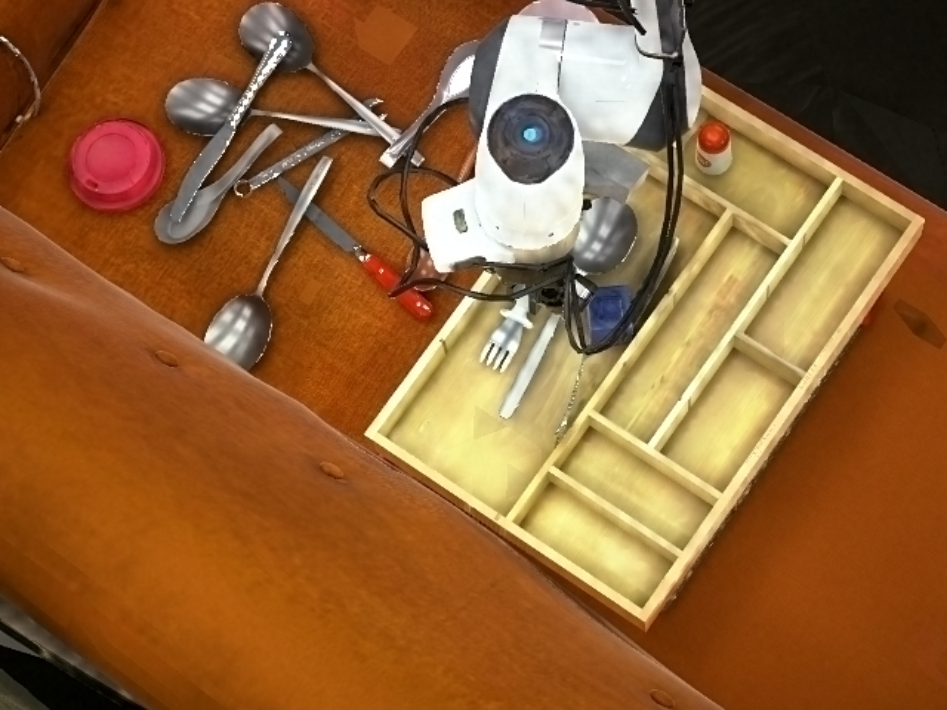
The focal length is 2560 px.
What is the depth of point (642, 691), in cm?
211.8
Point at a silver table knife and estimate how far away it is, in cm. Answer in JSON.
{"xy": [215, 148], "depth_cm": 251.3}
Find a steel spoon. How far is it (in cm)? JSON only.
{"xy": [197, 221], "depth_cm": 250.5}
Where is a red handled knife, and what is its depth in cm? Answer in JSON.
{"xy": [378, 266], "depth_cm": 247.3}
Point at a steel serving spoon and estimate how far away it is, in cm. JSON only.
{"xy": [271, 14], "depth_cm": 255.8}
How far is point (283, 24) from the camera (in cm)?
255.8
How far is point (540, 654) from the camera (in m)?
2.088
